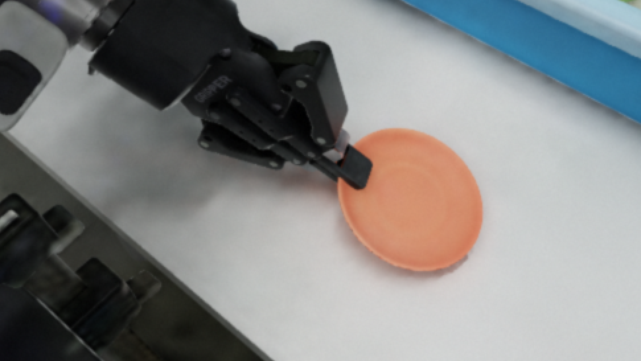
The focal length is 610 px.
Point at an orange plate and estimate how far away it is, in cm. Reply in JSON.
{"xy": [440, 197], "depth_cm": 40.1}
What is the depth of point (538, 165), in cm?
43.0
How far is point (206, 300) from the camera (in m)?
0.38
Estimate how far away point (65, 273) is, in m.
0.29
